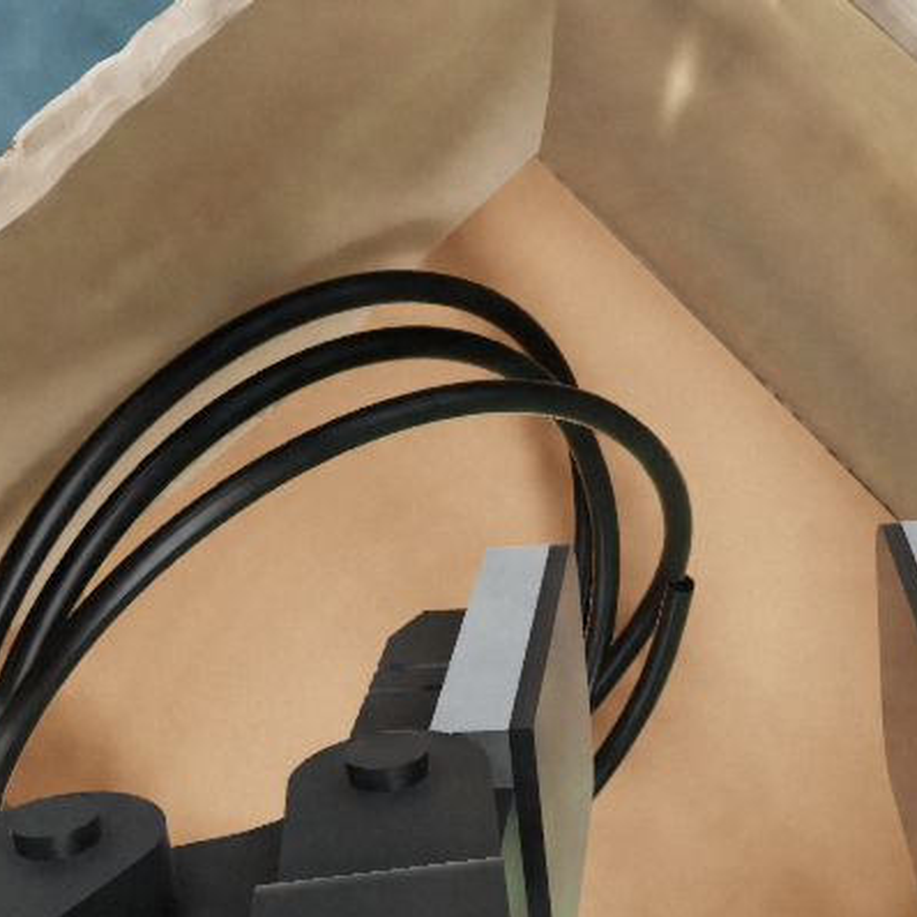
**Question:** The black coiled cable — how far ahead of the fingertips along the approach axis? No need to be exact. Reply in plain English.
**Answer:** To be level with the black coiled cable, the gripper must still advance 5 centimeters.

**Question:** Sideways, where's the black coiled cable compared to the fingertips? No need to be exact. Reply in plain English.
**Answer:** The sideways correction needed to align the end effector with the black coiled cable is 7 centimeters to the left.

